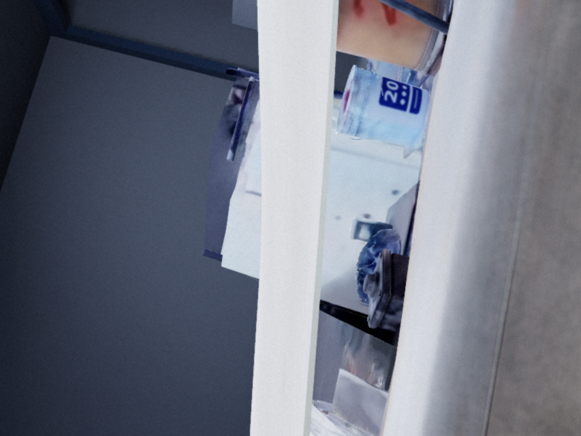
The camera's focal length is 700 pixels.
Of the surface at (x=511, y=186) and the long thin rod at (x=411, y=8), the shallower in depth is the surface at (x=511, y=186).
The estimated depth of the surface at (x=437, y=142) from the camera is 69 cm.
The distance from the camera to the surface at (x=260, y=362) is 23 cm.
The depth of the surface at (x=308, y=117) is 13 cm.
